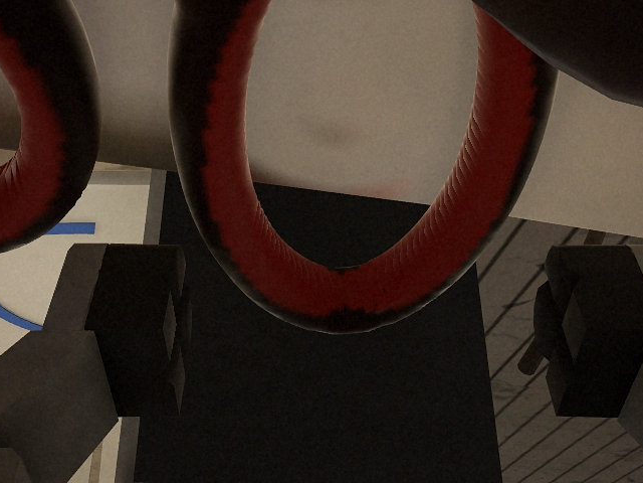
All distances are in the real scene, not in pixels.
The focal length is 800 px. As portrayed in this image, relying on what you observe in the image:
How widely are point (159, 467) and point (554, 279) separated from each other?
7.98 inches

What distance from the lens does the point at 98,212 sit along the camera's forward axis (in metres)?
0.743

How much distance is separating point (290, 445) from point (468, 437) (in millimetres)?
73

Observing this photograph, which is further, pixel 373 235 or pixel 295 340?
pixel 373 235

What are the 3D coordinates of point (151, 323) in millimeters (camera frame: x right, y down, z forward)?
(-20, 10, 96)

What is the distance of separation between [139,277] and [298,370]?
0.699 ft

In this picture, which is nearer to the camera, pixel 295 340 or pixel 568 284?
pixel 568 284

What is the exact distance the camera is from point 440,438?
1.025 ft

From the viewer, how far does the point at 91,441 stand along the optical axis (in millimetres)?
102

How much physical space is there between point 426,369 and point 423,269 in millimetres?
219

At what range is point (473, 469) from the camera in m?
0.310

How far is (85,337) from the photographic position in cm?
9.4

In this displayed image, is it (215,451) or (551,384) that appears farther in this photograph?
(215,451)

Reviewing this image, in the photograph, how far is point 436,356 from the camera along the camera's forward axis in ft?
1.083

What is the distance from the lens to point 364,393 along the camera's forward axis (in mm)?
312

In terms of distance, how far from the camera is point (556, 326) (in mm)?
110

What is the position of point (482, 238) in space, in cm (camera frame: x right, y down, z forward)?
(2.1, 0.0, 10.4)
